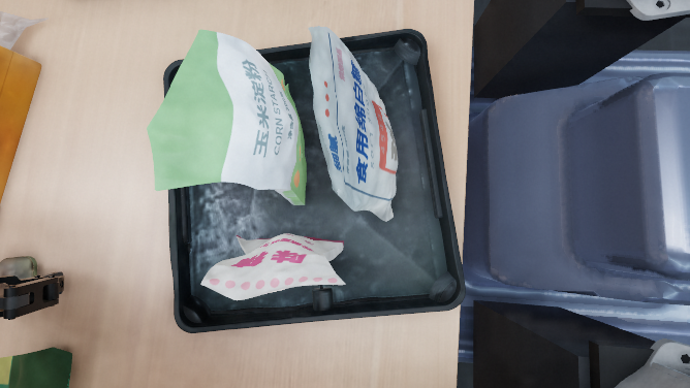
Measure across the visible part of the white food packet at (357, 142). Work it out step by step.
Actual size ~ 18.0 cm
Opposite edges: (329, 27), (376, 215)
Size in the image = sqrt((376 - 329)**2 + (215 - 27)**2) = 194 px
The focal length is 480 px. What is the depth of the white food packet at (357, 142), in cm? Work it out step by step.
Distance = focal length * actual size / size in the image = 480 * 18.0 / 194 = 44.5 cm
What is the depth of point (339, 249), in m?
0.482
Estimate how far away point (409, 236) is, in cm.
48.2
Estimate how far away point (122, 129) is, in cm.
53.9
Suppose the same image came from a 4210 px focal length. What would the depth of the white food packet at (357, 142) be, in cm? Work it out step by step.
Distance = focal length * actual size / size in the image = 4210 * 18.0 / 194 = 390.6 cm
